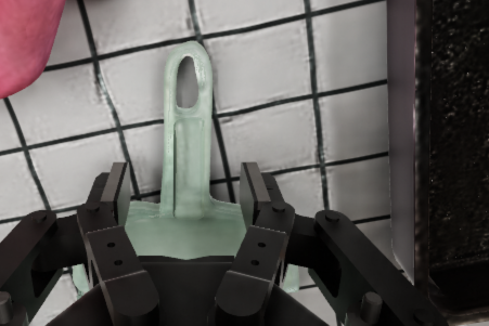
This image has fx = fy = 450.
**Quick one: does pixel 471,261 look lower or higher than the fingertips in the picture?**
Pixel 471,261 is lower in the picture.

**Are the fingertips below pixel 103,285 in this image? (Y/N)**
N.

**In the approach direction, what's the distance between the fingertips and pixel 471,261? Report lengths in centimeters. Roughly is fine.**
About 1 cm along the axis.

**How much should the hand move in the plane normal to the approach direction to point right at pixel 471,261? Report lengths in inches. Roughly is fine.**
Move the gripper 6 in right and 2 in down.

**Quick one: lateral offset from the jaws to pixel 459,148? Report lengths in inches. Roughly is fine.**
It's 5 in right.

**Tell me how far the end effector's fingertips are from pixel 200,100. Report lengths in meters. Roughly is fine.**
Looks like 0.04 m.

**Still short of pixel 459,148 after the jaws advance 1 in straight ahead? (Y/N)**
N

